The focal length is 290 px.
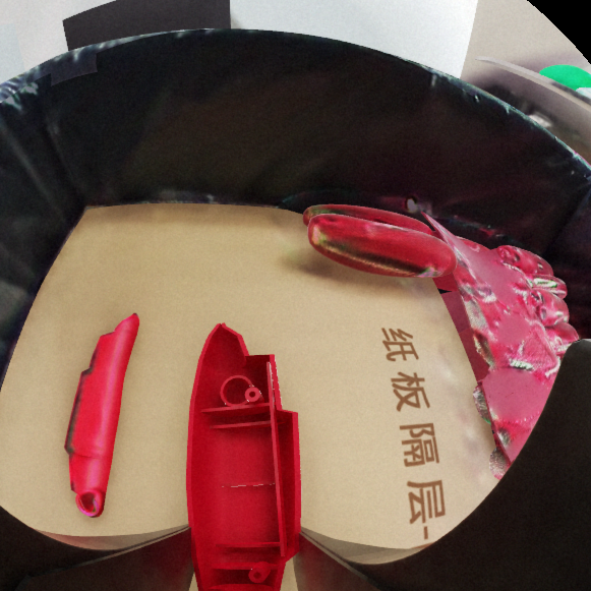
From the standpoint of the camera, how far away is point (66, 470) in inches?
4.07

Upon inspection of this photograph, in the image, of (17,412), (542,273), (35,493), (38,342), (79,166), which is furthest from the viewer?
(542,273)

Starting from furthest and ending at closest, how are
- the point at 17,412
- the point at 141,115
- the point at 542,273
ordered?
the point at 542,273, the point at 141,115, the point at 17,412

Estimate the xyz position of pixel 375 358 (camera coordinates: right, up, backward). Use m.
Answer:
(0.052, -0.039, -0.181)

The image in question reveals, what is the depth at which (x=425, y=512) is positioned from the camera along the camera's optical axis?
0.394 feet

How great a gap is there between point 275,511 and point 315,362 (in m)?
0.096

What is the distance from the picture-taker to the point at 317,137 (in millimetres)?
214

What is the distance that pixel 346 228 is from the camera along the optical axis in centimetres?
20.0

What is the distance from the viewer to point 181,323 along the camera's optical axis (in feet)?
0.578

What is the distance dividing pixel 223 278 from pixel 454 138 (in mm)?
230

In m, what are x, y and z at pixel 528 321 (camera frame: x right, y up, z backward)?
(0.213, -0.016, -0.208)

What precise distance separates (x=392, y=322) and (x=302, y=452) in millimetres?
110

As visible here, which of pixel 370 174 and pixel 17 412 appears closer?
pixel 17 412

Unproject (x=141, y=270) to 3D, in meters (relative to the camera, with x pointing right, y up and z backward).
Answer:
(-0.114, 0.022, -0.198)

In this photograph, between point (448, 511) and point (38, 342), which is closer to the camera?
point (448, 511)

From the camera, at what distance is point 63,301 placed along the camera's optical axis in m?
0.172

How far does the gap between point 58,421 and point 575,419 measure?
0.200 m

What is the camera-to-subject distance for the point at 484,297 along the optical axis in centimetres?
20.8

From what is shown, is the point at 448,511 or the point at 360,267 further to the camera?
the point at 360,267

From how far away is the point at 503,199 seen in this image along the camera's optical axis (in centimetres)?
25.0

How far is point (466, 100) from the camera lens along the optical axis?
181 millimetres

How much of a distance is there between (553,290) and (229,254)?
35.5 centimetres

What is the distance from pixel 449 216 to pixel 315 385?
0.733 feet
